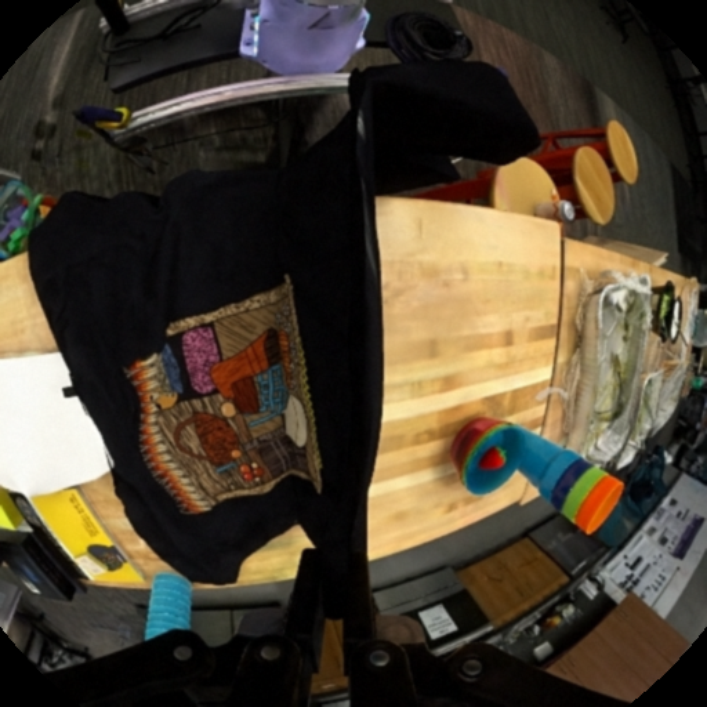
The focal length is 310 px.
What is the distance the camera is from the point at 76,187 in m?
0.854

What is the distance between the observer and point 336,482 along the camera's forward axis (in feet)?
0.876

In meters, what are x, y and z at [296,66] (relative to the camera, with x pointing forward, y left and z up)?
(0.278, 0.076, 0.381)

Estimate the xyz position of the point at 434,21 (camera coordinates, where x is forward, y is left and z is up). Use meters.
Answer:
(0.294, -0.140, 0.576)

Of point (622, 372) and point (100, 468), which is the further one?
point (622, 372)

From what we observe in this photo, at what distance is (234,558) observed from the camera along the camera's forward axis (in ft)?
1.279

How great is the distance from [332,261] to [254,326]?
138mm

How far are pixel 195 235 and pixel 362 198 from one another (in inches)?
10.25

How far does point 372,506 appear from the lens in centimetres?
44.4

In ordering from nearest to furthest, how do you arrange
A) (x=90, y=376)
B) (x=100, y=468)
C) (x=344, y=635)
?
(x=344, y=635), (x=90, y=376), (x=100, y=468)

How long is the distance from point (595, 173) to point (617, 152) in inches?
12.31

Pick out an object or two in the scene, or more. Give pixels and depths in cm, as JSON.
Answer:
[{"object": "bowl", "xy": [493, 478], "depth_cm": 44.6}, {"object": "orange plastic tumbler", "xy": [586, 518], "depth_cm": 28.7}, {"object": "clear plastic wrap", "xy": [572, 369], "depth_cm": 49.7}]

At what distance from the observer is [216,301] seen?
11.78 inches

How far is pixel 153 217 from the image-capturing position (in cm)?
25.1

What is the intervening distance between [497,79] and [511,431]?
0.462 meters

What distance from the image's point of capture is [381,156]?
0.197m

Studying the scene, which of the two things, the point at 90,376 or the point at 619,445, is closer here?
the point at 90,376

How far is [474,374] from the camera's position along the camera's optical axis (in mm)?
434
